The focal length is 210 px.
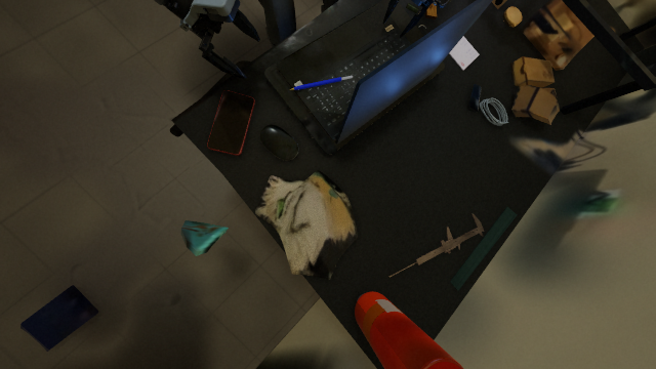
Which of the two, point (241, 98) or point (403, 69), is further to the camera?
point (241, 98)

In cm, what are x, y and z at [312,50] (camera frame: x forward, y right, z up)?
(52.6, -4.0, 33.3)

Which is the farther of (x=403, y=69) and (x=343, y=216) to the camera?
(x=343, y=216)

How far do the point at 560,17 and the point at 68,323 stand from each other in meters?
2.30

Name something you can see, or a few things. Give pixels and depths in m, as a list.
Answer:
- black mouse [274,133]: 0.491 m
- open laptop [293,99]: 0.519 m
- red cylindrical bottle [407,341]: 0.307 m
- blue box [50,328]: 0.932 m
- beige rag [319,233]: 0.492 m

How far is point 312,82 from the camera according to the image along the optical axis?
0.52 m

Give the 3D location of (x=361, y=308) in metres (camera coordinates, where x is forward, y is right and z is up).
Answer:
(0.445, 0.070, -0.260)

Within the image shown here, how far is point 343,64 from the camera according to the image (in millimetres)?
539

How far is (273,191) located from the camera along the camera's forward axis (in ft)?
1.64

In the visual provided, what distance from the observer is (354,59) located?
545 mm

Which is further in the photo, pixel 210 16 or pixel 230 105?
pixel 230 105

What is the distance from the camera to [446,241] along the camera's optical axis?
57.5 centimetres

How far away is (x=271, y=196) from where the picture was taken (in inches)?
19.54

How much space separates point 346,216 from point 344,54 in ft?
1.35

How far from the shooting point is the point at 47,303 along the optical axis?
939 mm

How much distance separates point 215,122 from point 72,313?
1240 millimetres

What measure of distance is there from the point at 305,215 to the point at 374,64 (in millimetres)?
431

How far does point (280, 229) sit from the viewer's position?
0.48 meters
